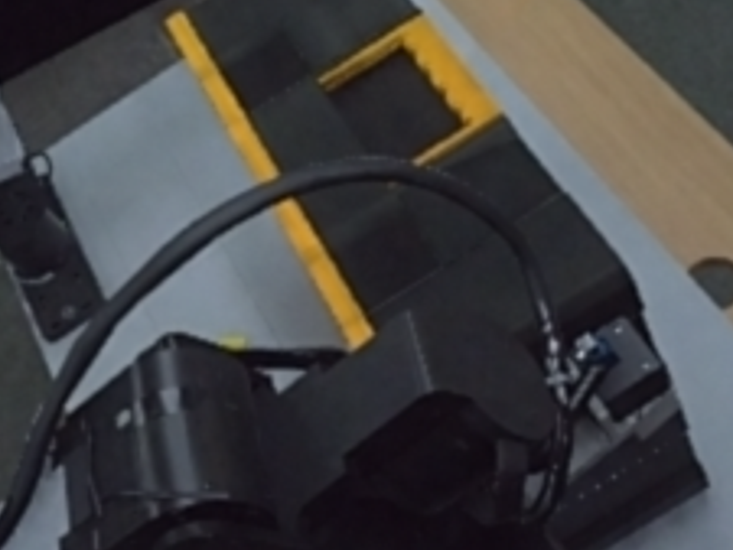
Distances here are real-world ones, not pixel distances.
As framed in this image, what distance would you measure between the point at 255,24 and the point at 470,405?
0.510m

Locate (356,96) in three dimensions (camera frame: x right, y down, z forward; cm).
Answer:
(-0.7, -11.7, 89.1)

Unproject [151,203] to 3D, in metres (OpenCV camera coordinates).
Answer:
(-0.210, -0.070, 1.321)

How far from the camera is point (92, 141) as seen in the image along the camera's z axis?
1.395 m

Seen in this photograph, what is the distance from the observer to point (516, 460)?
49.5 cm

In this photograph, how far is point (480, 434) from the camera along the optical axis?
496 millimetres

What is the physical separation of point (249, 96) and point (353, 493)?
17.72 inches

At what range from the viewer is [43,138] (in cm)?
237.5

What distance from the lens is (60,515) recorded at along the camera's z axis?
512mm

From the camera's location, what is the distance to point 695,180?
3.775 feet

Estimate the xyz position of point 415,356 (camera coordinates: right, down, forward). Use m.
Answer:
(0.017, 0.029, 0.488)

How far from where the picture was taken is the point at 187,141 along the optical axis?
134.8 cm

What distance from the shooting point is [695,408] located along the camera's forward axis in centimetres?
102.5

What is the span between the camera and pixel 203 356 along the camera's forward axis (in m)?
0.514
